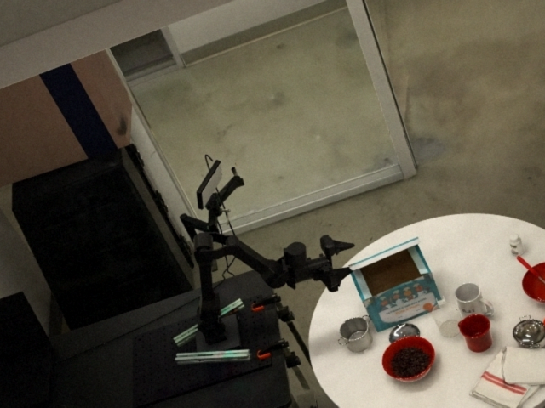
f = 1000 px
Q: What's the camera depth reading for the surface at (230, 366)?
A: 10.1 feet.
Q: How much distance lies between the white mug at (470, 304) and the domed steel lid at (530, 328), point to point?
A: 0.6 feet.
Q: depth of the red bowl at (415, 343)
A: 10.1 feet.
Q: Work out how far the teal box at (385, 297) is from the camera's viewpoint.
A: 10.2 feet.
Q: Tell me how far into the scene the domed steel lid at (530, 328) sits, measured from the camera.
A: 9.7 feet.
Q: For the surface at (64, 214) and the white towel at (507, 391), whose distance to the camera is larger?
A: The surface at (64, 214).
